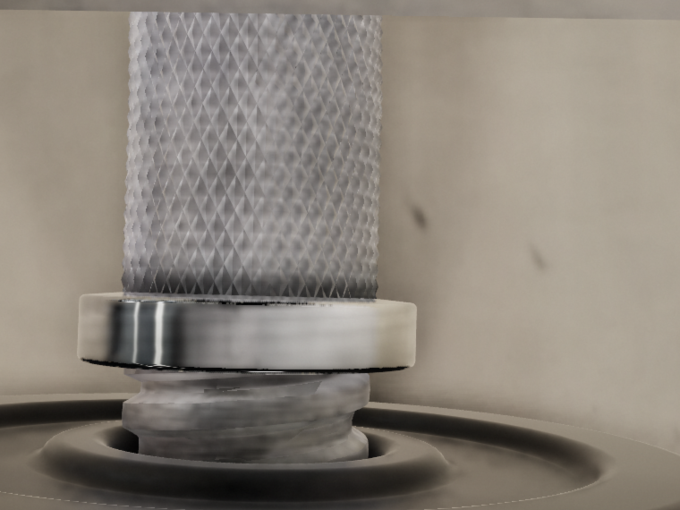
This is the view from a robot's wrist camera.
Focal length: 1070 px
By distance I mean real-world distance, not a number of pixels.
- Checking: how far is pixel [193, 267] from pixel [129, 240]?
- Going straight from pixel [193, 267] to pixel [129, 240] covers 0.4 inches.
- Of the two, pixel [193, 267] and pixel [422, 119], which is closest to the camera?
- Checking pixel [193, 267] against pixel [422, 119], the one with less depth is pixel [193, 267].
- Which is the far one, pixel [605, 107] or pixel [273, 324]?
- Of pixel [605, 107] and pixel [273, 324], the more remote from the camera is pixel [605, 107].
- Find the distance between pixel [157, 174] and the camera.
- As far as I can tell, pixel [157, 174] is 3.9 inches from the camera.
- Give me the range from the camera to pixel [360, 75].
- The depth of pixel [360, 75] is 4.0 inches.
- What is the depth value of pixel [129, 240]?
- Looking through the camera, pixel [129, 240] is about 4.1 inches away.
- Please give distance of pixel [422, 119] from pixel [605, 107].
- The actual distance between pixel [422, 119] and pixel [605, 107] is close to 1.0 inches.
